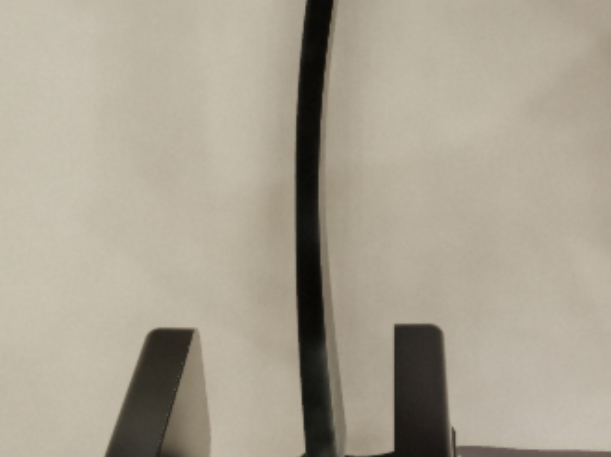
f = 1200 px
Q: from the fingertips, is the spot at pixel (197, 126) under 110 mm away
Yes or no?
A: yes
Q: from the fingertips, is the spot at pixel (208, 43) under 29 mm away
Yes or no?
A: no
